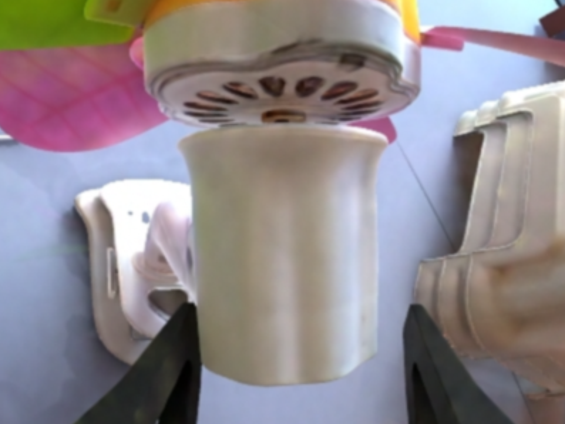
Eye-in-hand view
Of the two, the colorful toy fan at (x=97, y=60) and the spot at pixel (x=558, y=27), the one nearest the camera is the colorful toy fan at (x=97, y=60).
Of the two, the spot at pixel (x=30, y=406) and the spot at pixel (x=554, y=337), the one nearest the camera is the spot at pixel (x=30, y=406).
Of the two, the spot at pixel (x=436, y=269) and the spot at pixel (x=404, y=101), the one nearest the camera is the spot at pixel (x=404, y=101).
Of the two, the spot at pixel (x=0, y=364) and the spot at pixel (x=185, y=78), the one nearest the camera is the spot at pixel (x=185, y=78).
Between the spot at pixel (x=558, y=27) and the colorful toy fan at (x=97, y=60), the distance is ninety-one centimetres.
